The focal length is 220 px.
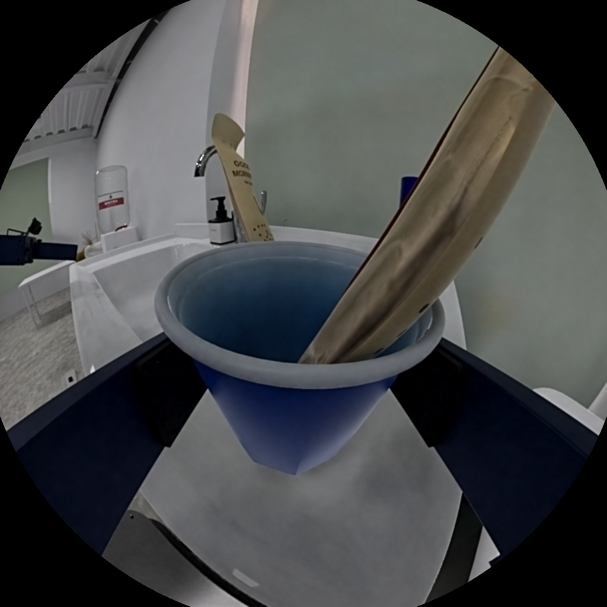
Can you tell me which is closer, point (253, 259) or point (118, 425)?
point (118, 425)

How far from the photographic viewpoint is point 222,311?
0.260 ft

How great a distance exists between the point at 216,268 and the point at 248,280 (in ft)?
0.053

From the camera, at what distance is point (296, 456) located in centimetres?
5.5

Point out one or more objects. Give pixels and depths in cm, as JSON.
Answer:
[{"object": "toothbrush sachet", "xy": [447, 187], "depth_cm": 2.0}, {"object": "water cooler", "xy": [116, 198], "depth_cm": 104.4}]

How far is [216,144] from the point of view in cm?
13.2

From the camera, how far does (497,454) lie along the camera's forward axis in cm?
2.3

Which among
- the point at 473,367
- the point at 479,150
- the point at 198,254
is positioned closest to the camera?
the point at 479,150

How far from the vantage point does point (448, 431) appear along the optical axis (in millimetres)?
40

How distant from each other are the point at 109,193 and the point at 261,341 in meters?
1.766

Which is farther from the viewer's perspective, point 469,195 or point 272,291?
point 272,291

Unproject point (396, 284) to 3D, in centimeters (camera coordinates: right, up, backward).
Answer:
(1.2, 0.2, -2.6)

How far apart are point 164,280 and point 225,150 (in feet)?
0.486

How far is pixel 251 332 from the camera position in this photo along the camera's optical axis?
0.310 ft

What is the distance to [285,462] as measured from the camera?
0.062 metres

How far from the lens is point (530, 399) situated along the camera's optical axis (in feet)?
0.070

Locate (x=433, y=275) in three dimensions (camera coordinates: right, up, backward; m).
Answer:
(0.015, 0.003, -0.023)
